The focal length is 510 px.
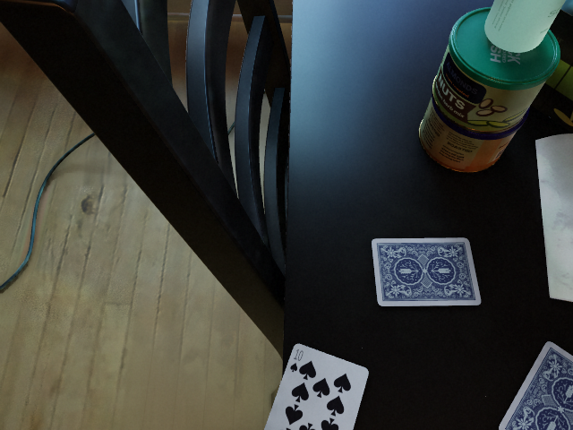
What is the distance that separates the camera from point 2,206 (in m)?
1.325

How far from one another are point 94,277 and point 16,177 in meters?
0.386

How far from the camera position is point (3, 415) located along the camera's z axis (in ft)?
3.549

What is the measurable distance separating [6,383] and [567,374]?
112.1cm

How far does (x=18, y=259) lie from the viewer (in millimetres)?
1254

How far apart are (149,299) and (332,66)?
0.831 meters

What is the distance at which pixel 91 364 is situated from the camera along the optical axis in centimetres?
113.3

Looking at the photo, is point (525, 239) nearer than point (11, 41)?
Yes

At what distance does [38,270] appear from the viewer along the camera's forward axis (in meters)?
1.239

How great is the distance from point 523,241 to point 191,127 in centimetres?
32.9

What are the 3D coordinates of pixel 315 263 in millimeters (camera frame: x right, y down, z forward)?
(26, 43, 450)

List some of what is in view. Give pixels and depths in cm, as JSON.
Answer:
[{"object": "tub", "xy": [480, 110], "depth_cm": 41.8}, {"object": "tin", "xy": [479, 158], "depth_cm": 47.2}]

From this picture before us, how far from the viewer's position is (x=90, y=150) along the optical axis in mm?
1412

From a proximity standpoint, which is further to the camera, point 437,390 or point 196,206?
point 437,390

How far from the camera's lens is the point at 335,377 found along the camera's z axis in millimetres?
403

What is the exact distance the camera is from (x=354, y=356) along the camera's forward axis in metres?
0.412

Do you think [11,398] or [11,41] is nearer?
[11,398]

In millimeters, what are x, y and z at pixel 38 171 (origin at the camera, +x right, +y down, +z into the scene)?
(-672, -117, 1377)
